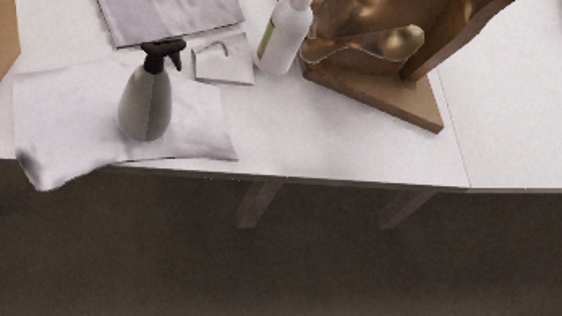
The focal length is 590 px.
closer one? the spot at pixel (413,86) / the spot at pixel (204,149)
spot at pixel (204,149)
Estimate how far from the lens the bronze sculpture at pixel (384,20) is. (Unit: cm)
99.1
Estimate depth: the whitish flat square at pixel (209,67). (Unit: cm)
101.9
